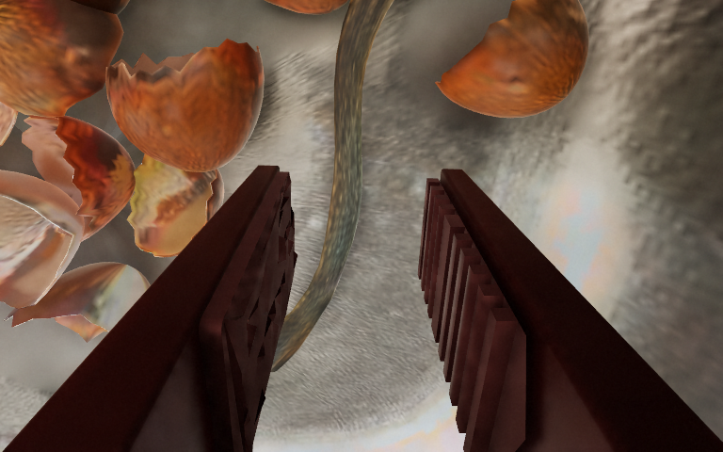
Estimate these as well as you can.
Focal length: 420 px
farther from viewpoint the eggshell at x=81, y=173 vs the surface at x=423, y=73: the surface at x=423, y=73
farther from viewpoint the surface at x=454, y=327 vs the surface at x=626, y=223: the surface at x=626, y=223
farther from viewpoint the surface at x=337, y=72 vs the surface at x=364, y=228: the surface at x=364, y=228
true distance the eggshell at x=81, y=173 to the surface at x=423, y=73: 4.5 in
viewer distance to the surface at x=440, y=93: 6.1 in
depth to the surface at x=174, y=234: 6.1 in
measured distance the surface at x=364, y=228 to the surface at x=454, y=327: 4.9 in
